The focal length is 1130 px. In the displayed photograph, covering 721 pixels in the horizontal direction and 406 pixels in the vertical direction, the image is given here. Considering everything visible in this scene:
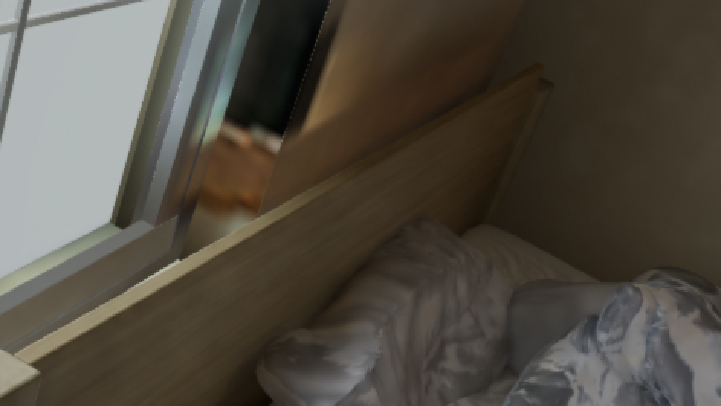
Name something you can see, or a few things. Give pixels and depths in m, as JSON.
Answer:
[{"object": "pillow", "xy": [440, 289], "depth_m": 1.727}]

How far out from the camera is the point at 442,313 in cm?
174.7

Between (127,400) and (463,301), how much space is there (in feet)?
2.39

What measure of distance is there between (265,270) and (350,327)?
198 millimetres

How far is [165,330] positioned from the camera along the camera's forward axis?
3.956ft

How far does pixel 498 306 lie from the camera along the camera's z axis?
6.238ft

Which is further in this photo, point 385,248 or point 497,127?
point 497,127

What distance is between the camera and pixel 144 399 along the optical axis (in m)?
1.25

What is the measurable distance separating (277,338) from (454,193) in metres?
0.62

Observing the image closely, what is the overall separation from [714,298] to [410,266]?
0.68 meters

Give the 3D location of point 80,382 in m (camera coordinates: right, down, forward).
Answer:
(-0.256, 0.167, 1.089)

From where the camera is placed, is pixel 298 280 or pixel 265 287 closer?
pixel 265 287

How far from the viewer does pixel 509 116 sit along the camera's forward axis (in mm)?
2171

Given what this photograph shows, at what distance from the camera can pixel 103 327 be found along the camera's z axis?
3.522 ft

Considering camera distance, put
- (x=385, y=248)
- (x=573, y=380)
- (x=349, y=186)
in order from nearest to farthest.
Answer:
(x=349, y=186)
(x=573, y=380)
(x=385, y=248)

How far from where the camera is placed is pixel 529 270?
7.263 feet

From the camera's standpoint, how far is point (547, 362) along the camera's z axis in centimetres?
169.7

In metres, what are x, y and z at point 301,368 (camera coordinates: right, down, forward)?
(-0.072, 0.207, 1.431)
